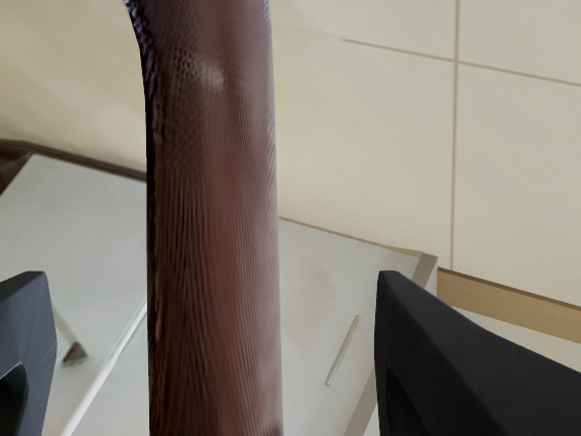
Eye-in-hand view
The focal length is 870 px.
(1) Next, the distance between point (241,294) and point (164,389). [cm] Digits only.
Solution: 2.2
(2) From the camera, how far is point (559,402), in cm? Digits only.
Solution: 6.9
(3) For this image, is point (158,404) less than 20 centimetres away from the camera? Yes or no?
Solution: yes
